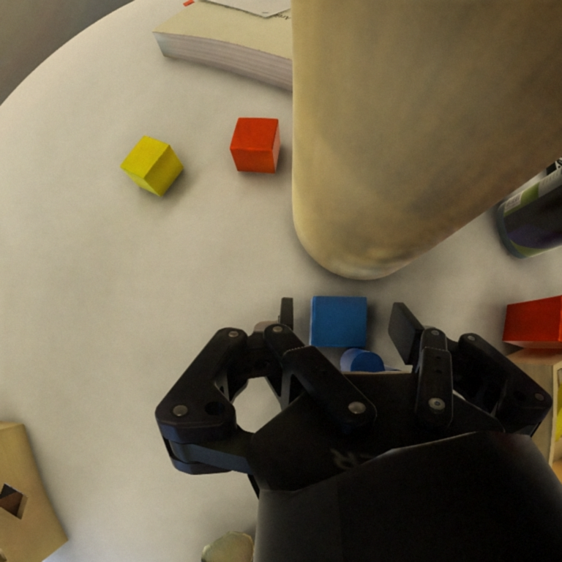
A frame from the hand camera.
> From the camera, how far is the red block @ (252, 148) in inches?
6.7 in
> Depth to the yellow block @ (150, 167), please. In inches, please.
6.8 in
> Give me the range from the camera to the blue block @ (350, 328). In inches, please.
6.3 in
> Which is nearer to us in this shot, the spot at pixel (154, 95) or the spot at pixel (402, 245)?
the spot at pixel (402, 245)
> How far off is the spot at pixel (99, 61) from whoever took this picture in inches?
10.0 in
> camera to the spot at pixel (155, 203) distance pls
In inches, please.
7.9 in
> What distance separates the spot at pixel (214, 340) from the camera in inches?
4.3 in
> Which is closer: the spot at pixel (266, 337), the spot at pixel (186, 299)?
the spot at pixel (266, 337)
